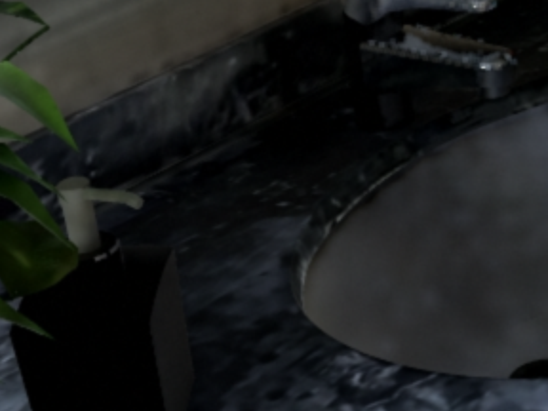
Q: Kindly provide the distance between pixel [408, 195] and the black soap dispenser at [124, 335].
[A] 31.3 inches
[B] 16.1 inches
A: B
Q: distance pixel [520, 219] and pixel [204, 324]
[A] 14.2 inches
[B] 7.2 inches
[C] 27.8 inches
A: A
Q: i need the depth for the black soap dispenser at [124, 335]
[A] 15.7 inches
[B] 5.3 inches
[C] 9.2 inches
[D] 27.1 inches
A: D
Q: Is pixel [472, 191] further back in the scene than pixel [23, 400]?
[A] Yes
[B] No
A: A
